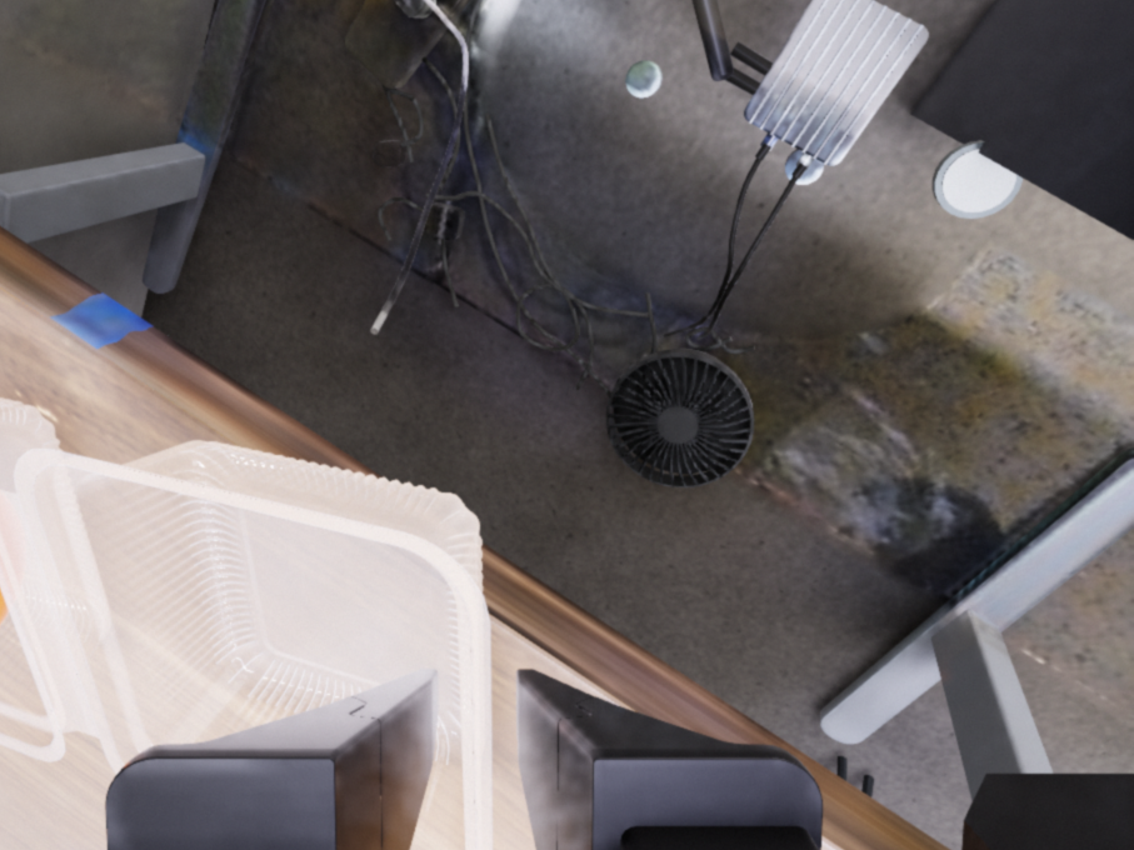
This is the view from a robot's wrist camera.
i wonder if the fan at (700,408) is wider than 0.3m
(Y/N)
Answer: N
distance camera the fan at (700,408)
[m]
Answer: About 1.003m
